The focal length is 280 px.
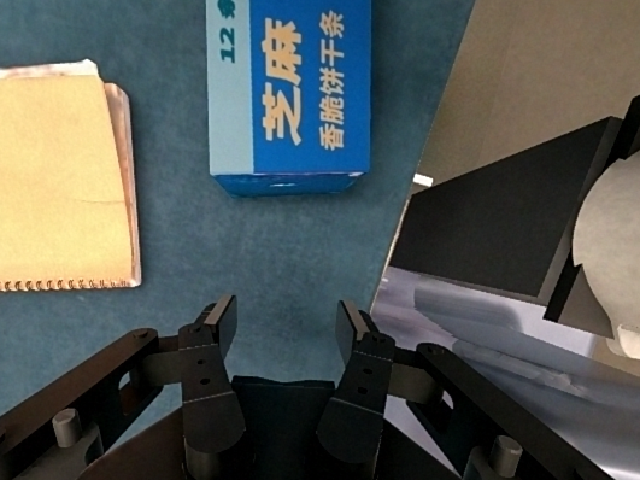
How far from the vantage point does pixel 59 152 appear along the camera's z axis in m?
0.181

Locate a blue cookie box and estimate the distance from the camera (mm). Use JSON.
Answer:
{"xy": [315, 100], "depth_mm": 179}

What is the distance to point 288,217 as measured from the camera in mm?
223

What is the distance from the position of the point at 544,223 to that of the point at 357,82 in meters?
0.202

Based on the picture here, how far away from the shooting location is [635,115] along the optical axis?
0.252 metres

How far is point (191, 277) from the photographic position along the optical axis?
8.32 inches

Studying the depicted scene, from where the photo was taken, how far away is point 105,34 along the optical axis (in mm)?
209

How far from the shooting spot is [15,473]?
0.044 meters

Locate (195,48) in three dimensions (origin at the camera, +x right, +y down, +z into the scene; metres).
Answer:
(-0.095, -0.136, 0.218)

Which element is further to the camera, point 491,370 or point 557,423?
point 491,370

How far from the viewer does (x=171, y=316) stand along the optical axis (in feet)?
0.682

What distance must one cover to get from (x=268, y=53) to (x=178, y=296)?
17.5 centimetres

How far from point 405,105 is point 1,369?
38.8cm

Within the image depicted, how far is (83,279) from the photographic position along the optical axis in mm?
189

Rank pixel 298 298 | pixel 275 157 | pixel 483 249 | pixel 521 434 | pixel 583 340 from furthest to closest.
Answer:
1. pixel 583 340
2. pixel 483 249
3. pixel 298 298
4. pixel 275 157
5. pixel 521 434

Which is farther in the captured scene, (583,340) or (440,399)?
(583,340)

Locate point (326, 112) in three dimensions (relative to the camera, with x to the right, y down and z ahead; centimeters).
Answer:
(-0.1, -7.0, 17.9)

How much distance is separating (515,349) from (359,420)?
1.384 feet
